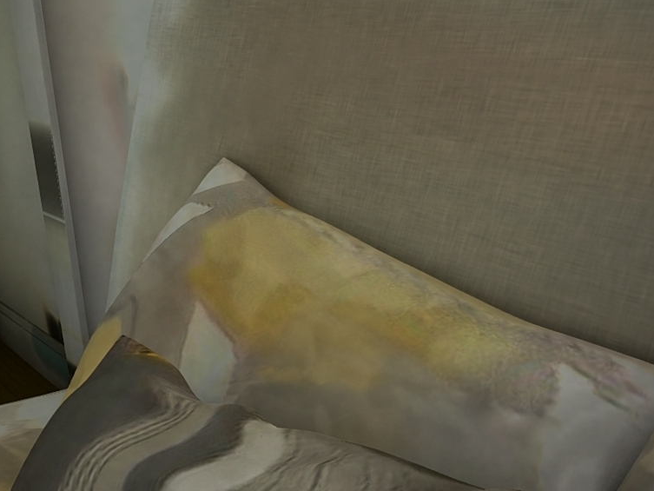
### Compare point (546, 108) with point (513, 442): which one is closer to the camera?
point (513, 442)

### Who is nearer to the camera, point (607, 63) or point (53, 149)?
point (607, 63)

### Tell which is farther away: point (177, 186) or point (218, 441).
point (177, 186)

### what depth is point (364, 402) at
Give it in cm.
approx. 45.2 cm

### Measure point (513, 442) to point (177, 186), straight line. Give it in cm.
approx. 64.2 cm

### what's the real distance point (218, 441) to point (546, 108)
Give it in cm.
approx. 40.8 cm

